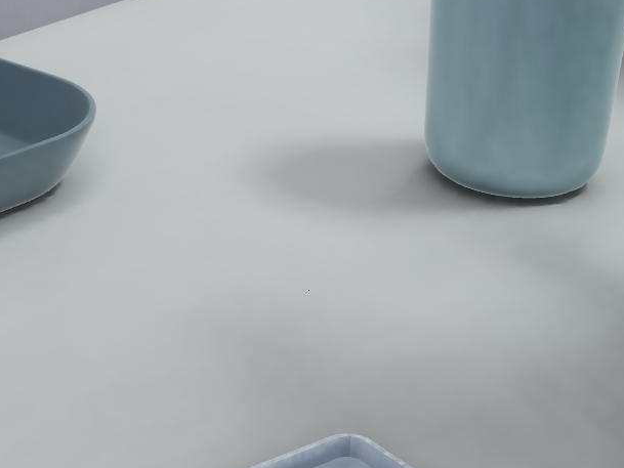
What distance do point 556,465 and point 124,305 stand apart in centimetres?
13.5

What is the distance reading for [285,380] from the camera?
0.40 m

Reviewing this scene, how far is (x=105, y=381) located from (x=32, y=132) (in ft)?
0.56

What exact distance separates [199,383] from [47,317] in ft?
0.18

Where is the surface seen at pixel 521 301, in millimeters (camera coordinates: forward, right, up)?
(452, 62, -20)

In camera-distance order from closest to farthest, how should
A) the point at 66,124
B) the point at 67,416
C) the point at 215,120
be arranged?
1. the point at 67,416
2. the point at 66,124
3. the point at 215,120

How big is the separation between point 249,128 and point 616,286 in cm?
17.0

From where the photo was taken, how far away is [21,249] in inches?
18.38

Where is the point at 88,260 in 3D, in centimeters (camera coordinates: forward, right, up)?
(46.2, -6.7, -0.8)

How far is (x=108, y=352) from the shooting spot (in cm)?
41.0

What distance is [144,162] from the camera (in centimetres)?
53.8

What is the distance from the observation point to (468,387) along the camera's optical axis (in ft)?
1.32

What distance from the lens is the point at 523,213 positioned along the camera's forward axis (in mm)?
515

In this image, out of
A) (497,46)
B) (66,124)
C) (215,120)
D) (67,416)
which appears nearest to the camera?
(67,416)

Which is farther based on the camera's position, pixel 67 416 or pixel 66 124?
pixel 66 124

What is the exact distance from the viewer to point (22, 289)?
1.451ft

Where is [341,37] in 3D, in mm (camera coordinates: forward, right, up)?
(693, 13, 89)

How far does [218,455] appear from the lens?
1.204 feet

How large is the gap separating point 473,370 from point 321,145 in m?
0.17

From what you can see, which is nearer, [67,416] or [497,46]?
[67,416]

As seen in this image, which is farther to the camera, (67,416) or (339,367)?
(339,367)

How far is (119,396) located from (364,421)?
62 mm

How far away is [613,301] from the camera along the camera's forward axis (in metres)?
0.46
